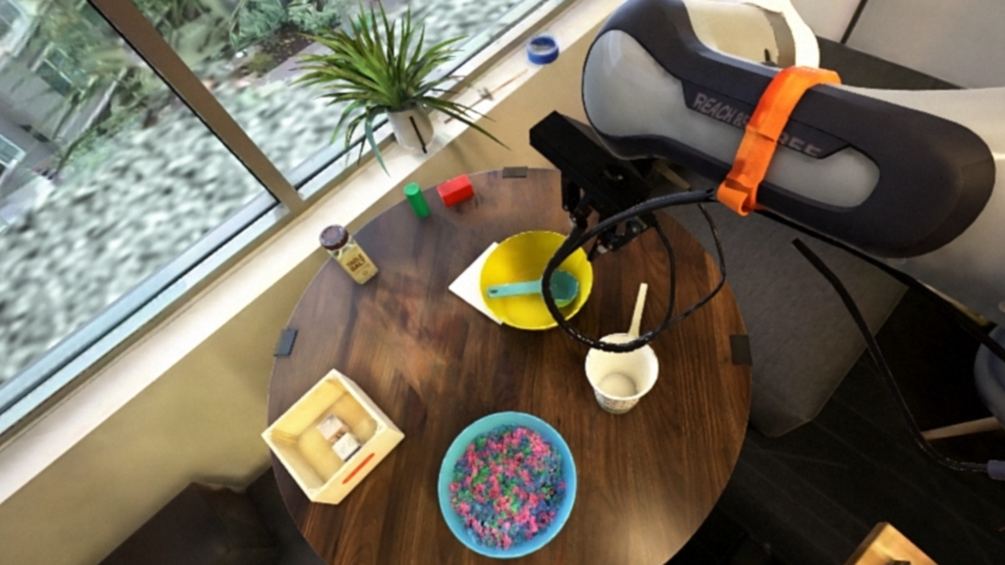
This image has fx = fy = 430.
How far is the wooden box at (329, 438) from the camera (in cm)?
61.9
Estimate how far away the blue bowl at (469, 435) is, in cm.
52.0
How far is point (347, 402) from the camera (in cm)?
66.5
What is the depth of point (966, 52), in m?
1.162
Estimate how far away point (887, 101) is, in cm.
19.0
